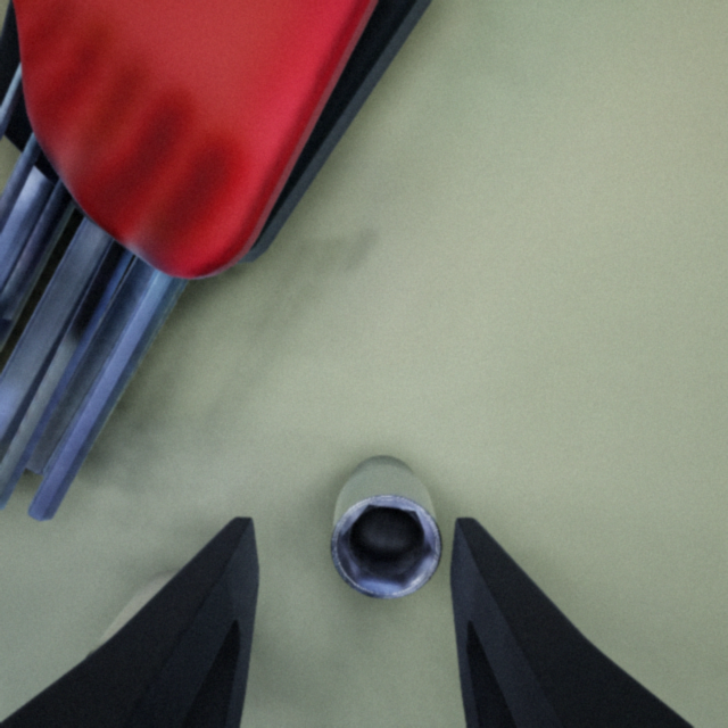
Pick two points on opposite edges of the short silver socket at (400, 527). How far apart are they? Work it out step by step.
Physical size ≈ 1.6 cm
Edges: (333, 527), (438, 527)
Size in pixels = 438 - 333 = 105 px
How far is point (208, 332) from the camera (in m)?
0.11
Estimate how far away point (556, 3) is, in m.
0.10
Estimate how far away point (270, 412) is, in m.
0.11
